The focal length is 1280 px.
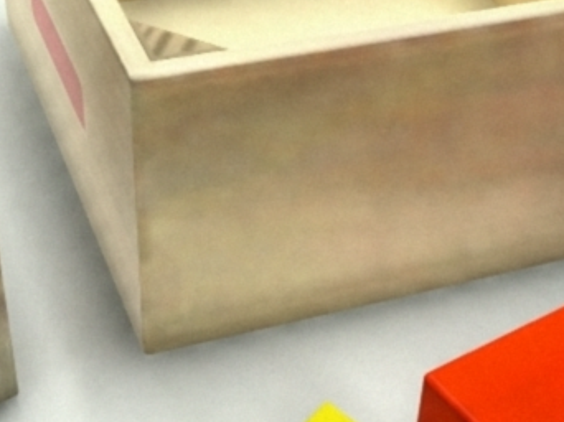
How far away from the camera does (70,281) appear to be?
0.263 m

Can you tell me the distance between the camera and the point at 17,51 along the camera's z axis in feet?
1.080

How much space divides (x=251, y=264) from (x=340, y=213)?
0.019 metres

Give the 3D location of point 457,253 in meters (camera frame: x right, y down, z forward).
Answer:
(0.036, 0.009, 0.261)

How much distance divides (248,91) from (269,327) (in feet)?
0.187

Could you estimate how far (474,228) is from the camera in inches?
10.15

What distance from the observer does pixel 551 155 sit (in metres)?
0.253

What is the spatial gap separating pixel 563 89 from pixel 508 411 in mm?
72

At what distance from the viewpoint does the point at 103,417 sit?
23.4cm

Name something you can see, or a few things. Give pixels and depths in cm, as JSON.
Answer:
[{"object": "wooden box", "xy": [434, 76], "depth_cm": 23.0}]

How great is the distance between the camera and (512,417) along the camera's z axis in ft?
0.652

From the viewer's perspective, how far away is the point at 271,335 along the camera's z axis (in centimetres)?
25.3

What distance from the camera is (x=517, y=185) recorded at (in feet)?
0.836

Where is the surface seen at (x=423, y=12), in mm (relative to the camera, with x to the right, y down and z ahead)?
(38, -53, 346)
